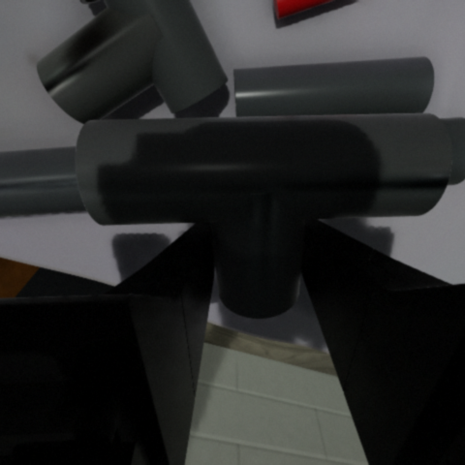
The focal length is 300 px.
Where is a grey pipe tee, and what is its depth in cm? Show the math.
Location: (139, 35)
Edges: (52, 98), (202, 27)
Apparent span = sqrt((202 - 52)^2 + (98 - 27)^2) = 166 px
True span ≈ 7.2 cm
Depth = focal length * true span / apparent span = 300 * 7.2 / 166 = 13.0 cm
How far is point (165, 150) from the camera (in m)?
0.074
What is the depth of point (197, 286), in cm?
7.6
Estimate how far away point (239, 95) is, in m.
0.137
